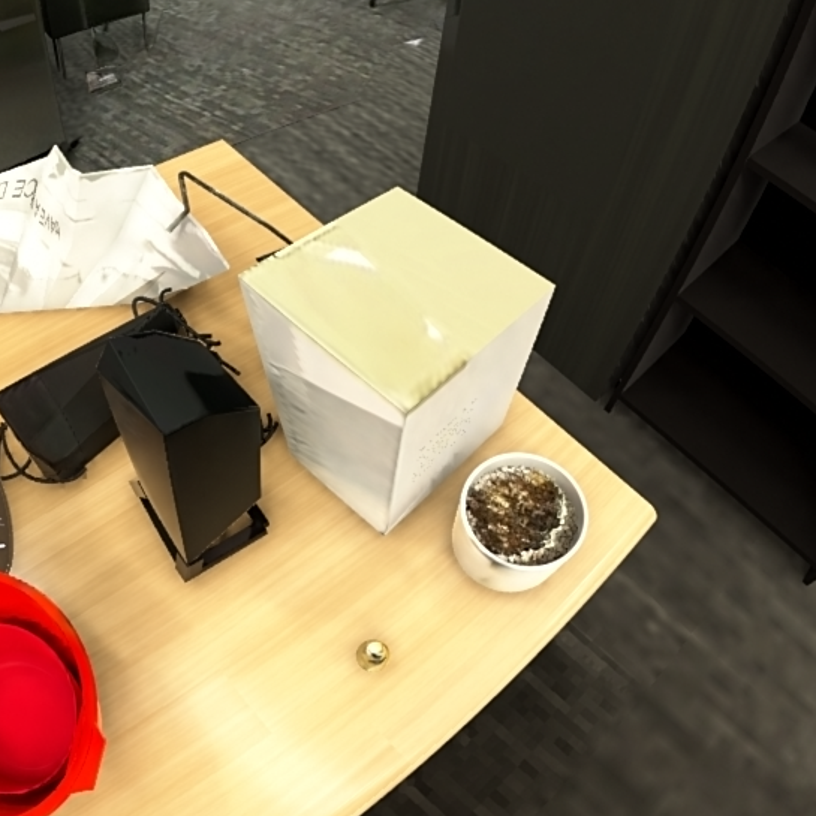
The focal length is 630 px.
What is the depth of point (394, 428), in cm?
31.0
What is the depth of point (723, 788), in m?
1.016
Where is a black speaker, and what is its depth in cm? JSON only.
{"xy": [208, 472], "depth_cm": 29.9}
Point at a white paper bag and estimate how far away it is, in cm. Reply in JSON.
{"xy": [20, 249], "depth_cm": 48.9}
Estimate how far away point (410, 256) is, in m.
0.369
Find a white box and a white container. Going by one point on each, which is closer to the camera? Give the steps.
White box: pixel (412, 340), depth ≈ 32.6 cm
White container: pixel (517, 523), depth ≈ 37.4 cm
Compare the depths: 32.6 < 37.4
Answer: white box
